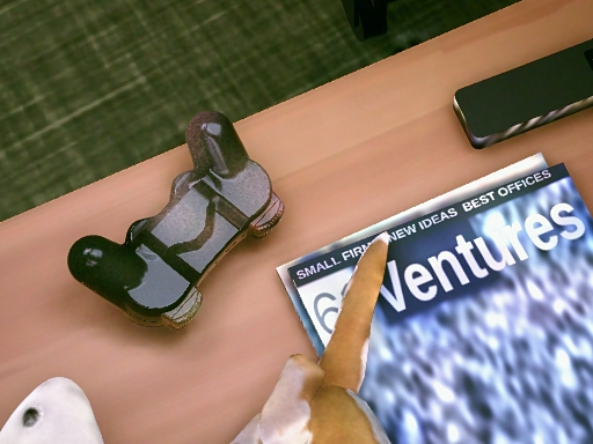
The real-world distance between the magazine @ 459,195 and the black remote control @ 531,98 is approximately 0.3 feet.
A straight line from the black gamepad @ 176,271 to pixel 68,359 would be 0.3 feet long.
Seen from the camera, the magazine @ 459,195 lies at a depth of 4.3 feet.
